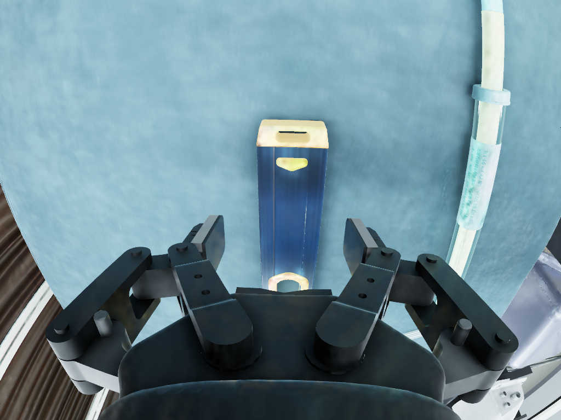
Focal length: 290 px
distance from the surface at 15,345 to the surface at 346,289?
84.2 centimetres
I'd like to know how much farther the surface at 521,350 is than the surface at 419,325 from where the camera is.
29.4 centimetres
How far off is the surface at 264,263 from whoever took this picture?
24.6 centimetres
I'd like to know which is nearer the camera: the surface at 271,385 or the surface at 346,289.
The surface at 271,385
How far away does the surface at 15,345 sit from the point where this was shot?
45.4 centimetres
